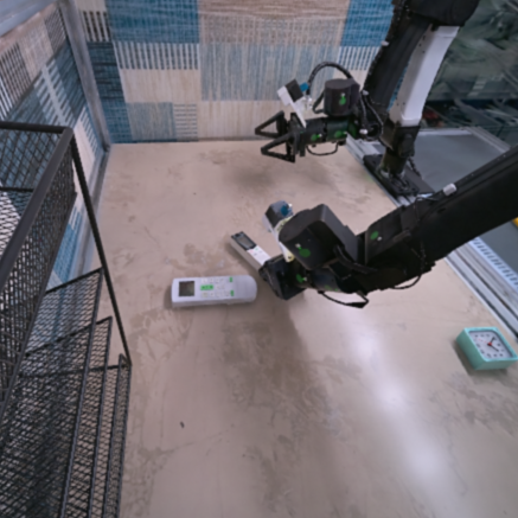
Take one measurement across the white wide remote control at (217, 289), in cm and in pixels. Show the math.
Real span ~ 14.7 cm
Edge pixels: (170, 292), (257, 288)
Span in pixels = sqrt((257 - 170)**2 + (292 - 288)**2) = 87 px
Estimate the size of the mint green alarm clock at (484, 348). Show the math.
Real span ~ 7.1 cm
Edge pixels: (468, 360), (503, 335)
Span in pixels = sqrt((503 - 468)**2 + (360 - 335)**2) = 43 px
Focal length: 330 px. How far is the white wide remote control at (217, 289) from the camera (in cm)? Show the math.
Depth = focal length * real span / span in pixels = 330 * 14.7 / 87 = 55.8 cm
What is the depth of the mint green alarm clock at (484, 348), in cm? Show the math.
Depth = focal length * real span / span in pixels = 330 * 7.1 / 43 = 54.5 cm
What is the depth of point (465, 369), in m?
0.510
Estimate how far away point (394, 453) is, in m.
0.419
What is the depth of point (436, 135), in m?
1.142
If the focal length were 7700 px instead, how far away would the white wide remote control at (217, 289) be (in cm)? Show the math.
Depth = focal length * real span / span in pixels = 7700 * 14.7 / 87 = 1301.0 cm
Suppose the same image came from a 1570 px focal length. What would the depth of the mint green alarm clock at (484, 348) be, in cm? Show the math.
Depth = focal length * real span / span in pixels = 1570 * 7.1 / 43 = 259.2 cm
